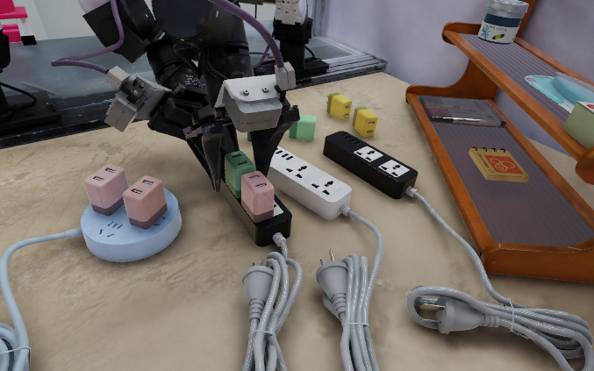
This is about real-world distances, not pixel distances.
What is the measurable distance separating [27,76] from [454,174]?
88.0 centimetres

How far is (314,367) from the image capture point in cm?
32.7

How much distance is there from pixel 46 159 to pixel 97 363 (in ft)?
1.218

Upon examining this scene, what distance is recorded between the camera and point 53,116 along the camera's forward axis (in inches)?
24.07

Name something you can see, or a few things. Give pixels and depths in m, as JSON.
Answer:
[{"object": "pink plug", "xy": [104, 200], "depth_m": 0.403}, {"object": "yellow plug", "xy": [366, 116], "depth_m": 0.651}, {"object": "white power strip", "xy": [318, 195], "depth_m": 0.475}]

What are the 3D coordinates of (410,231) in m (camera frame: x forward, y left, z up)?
(0.478, -0.149, -0.060)

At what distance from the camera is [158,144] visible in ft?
1.983

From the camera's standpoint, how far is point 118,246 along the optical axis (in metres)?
0.387

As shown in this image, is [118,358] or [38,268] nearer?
[118,358]

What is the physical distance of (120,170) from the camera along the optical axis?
41.5 centimetres

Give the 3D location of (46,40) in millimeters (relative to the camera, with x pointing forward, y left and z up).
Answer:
(963, 686, 396)

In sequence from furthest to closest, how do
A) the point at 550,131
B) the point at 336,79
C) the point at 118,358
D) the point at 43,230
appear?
1. the point at 336,79
2. the point at 43,230
3. the point at 550,131
4. the point at 118,358

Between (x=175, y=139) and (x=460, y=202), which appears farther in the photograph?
(x=175, y=139)

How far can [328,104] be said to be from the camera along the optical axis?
0.728 meters

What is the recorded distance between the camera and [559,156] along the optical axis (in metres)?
0.665

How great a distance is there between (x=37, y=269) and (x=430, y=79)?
2.928 ft

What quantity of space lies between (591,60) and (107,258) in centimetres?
82.9

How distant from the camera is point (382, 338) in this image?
0.355 m
